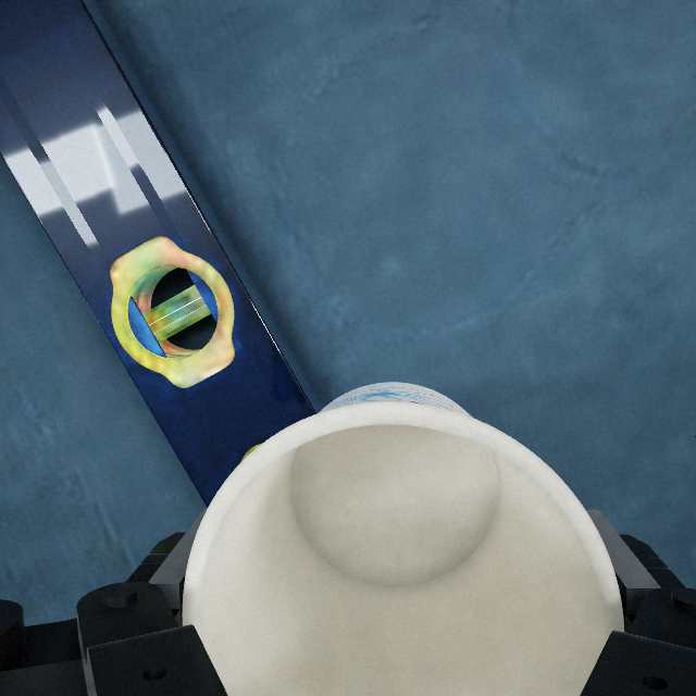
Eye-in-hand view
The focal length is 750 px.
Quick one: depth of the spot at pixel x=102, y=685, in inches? 3.0 inches
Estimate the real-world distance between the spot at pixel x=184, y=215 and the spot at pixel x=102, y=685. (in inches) 6.9 inches
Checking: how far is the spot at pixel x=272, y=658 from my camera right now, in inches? 5.6 inches
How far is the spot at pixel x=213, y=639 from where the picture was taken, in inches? 4.7 inches
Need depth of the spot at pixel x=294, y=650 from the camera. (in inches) 5.9 inches
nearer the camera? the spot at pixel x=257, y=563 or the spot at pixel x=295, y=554 The spot at pixel x=257, y=563
